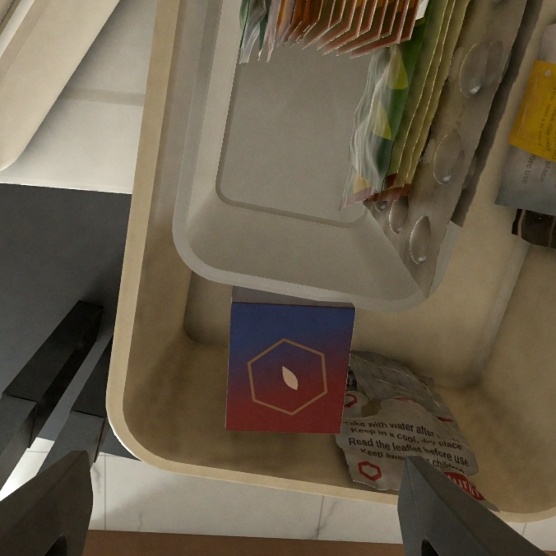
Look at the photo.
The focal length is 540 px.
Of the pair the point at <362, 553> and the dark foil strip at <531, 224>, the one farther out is the point at <362, 553>.
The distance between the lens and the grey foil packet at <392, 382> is 0.249 metres.
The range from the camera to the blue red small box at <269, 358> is 0.163 metres.
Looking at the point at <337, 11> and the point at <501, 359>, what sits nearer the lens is the point at <337, 11>.
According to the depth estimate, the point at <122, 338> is 0.173 metres from the camera.
